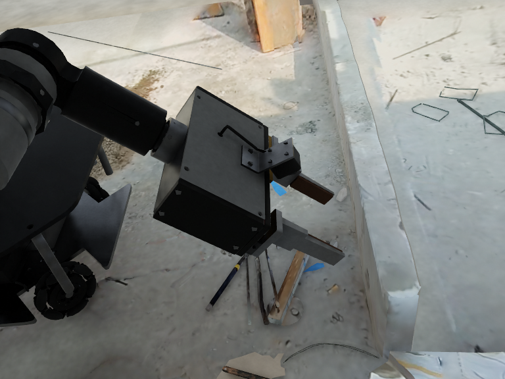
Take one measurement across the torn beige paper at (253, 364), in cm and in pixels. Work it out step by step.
Actual size ≈ 10.8 cm
Opposite edges: (226, 363), (280, 366)
Size in the image = √((280 − 226)² + (366 − 363)²) = 54 px
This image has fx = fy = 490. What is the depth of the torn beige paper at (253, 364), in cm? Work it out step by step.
Distance from the camera = focal length × actual size ÷ size in the image = 490 × 10.8 ÷ 54 = 98.0 cm
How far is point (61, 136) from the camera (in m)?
1.11
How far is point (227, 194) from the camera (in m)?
0.38
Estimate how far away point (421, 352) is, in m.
0.88
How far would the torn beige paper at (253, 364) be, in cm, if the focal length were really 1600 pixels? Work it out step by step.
Distance from the camera = focal length × actual size ÷ size in the image = 1600 × 10.8 ÷ 54 = 320.0 cm
